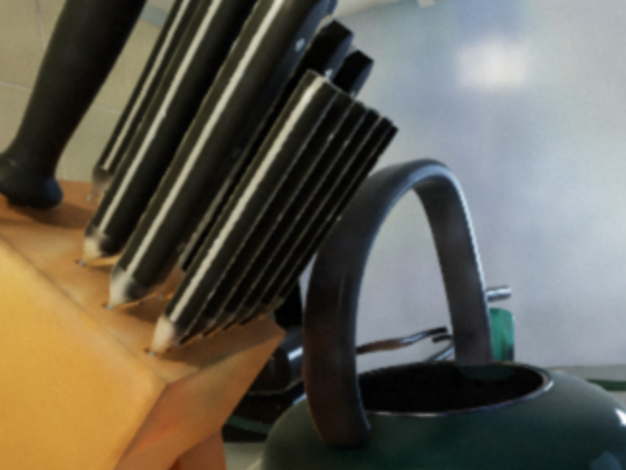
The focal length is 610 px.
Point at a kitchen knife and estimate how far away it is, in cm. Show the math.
Location: (278, 158)
Opposite edges: (157, 356), (325, 77)
Apparent size = sqrt((325 - 157)^2 + (356 - 77)^2) = 326 px
Physical size: about 10.3 cm
Distance from the camera = focal length * physical size / apparent size = 610 * 10.3 / 326 = 19.3 cm
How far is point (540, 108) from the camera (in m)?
0.71
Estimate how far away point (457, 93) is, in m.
0.74
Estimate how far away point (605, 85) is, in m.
0.69
